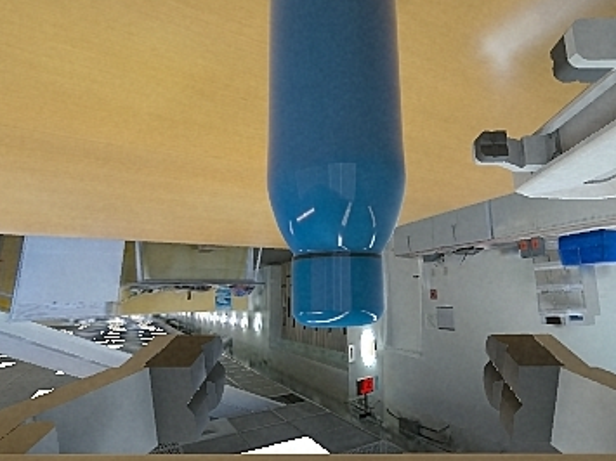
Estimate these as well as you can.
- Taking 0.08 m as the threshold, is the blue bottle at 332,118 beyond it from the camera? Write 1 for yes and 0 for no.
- 1
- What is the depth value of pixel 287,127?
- Around 0.151 m.
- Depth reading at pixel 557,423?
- Around 0.064 m.
